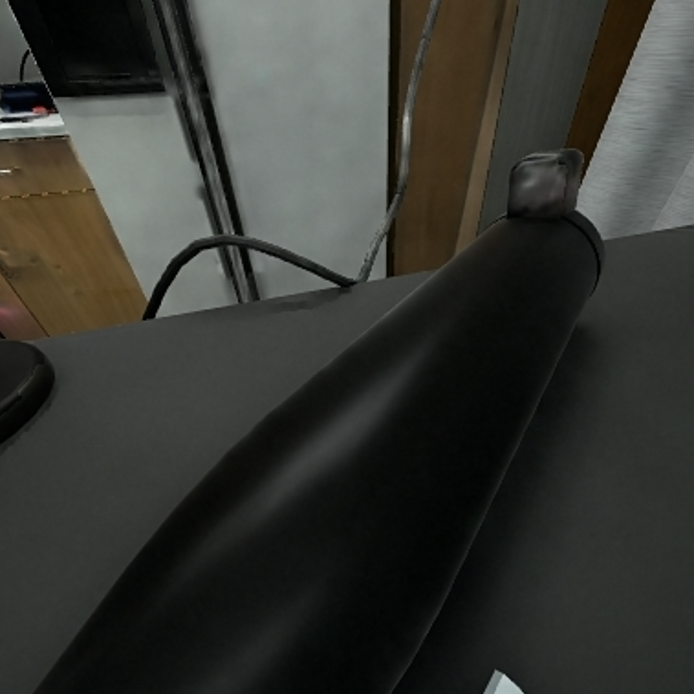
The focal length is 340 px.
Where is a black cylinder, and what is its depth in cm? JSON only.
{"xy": [253, 649], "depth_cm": 3.2}
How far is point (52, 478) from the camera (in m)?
0.083
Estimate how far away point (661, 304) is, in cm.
13.4
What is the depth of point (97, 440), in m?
0.092
